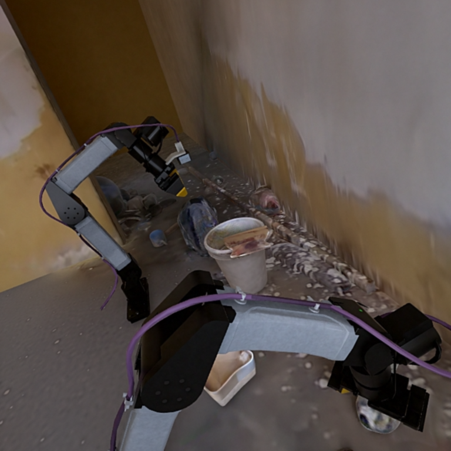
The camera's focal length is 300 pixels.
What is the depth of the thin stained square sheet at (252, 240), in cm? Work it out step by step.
True span ≈ 10.7 cm
Opposite edges: (228, 247), (267, 236)
Span in the image = √((267 − 228)² + (247 − 236)²) = 41 px
Distance = focal length × true span / span in the image = 300 × 10.7 / 41 = 78.3 cm
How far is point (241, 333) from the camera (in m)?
0.314
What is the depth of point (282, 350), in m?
0.351
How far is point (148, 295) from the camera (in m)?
1.039
